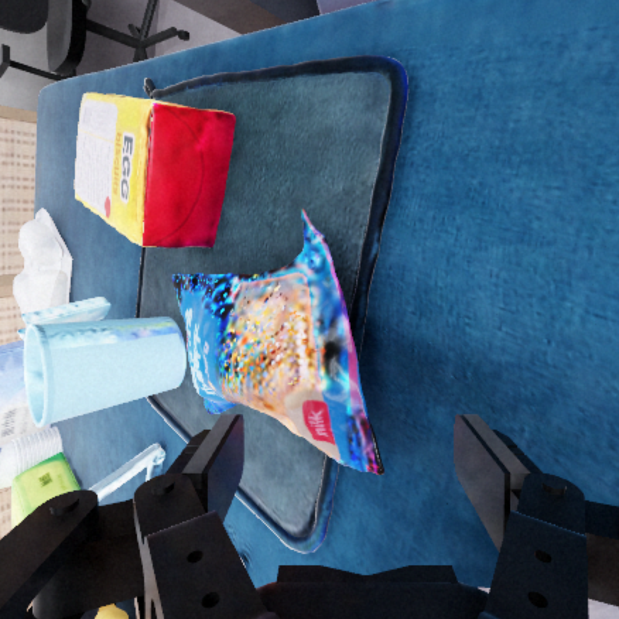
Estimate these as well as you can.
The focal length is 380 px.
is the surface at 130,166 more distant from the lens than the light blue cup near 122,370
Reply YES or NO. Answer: NO.
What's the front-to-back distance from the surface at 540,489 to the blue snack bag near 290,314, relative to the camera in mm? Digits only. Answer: 102
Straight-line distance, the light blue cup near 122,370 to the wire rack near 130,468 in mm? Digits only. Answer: 130
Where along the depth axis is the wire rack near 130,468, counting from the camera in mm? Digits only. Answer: 388
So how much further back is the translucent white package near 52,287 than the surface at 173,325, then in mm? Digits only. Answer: 241
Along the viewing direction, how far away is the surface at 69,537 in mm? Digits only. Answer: 83
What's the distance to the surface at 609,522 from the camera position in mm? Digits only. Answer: 86
